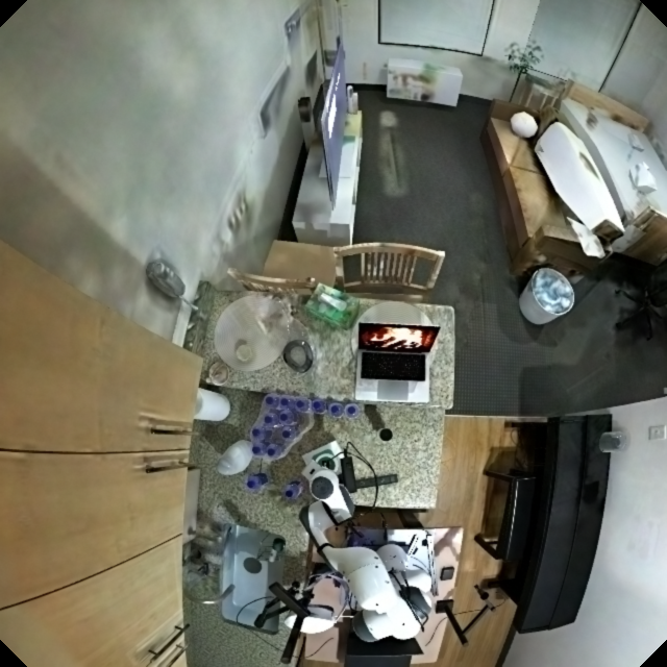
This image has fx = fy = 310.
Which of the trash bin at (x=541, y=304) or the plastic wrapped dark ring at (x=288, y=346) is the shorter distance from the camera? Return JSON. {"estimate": "plastic wrapped dark ring"}
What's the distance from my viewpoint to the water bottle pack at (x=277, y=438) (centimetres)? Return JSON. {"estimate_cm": 120}
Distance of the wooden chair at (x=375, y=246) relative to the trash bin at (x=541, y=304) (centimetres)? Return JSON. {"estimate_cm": 156}
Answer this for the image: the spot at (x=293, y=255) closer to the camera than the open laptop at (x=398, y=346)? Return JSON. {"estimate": false}
